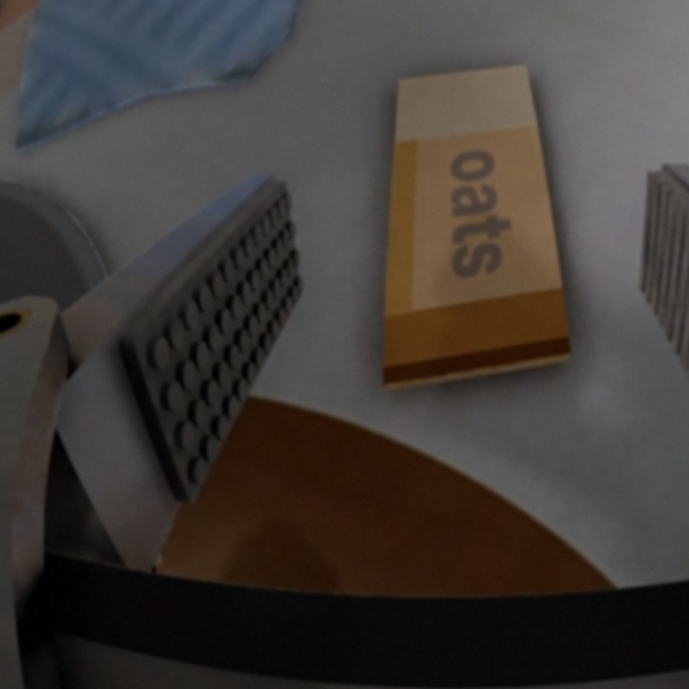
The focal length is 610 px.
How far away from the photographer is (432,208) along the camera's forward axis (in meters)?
0.165

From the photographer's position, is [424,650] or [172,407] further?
[172,407]

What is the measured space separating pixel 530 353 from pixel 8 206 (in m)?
0.193

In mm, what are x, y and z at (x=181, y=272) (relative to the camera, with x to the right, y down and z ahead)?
(-19, -8, 70)

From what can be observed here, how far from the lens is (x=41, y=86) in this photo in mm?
225

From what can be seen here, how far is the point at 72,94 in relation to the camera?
21.9 cm

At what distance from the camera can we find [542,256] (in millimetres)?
153

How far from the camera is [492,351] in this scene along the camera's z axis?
15.0cm

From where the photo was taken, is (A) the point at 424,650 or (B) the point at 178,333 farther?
(B) the point at 178,333

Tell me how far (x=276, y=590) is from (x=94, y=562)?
0.036 ft

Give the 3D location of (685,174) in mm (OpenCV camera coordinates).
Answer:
(52, -26, 81)

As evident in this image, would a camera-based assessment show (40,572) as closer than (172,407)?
Yes

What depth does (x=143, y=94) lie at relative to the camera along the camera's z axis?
0.685 feet

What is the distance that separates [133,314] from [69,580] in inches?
1.33

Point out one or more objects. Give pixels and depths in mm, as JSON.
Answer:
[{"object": "blue patterned cloth", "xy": [190, 13], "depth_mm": 216}]

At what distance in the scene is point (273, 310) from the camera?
97 millimetres

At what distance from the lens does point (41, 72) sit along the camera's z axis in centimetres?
22.8

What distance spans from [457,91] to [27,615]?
0.597ft
